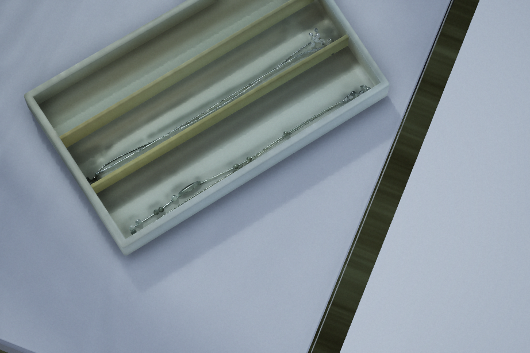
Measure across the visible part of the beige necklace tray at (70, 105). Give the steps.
True span: about 23.0 cm
Edge pixels: (73, 176), (341, 11)
Span in pixels = sqrt((341 - 73)^2 + (176 - 11)^2) = 315 px
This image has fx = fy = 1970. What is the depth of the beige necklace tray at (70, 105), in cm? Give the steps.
Distance from the camera = focal length * true span / span in pixels = 1970 * 23.0 / 315 = 143.8 cm
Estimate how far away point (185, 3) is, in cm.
142.6
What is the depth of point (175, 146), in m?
1.414
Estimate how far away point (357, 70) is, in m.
1.440
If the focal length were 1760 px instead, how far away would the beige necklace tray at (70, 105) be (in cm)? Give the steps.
Distance from the camera = focal length * true span / span in pixels = 1760 * 23.0 / 315 = 128.5 cm
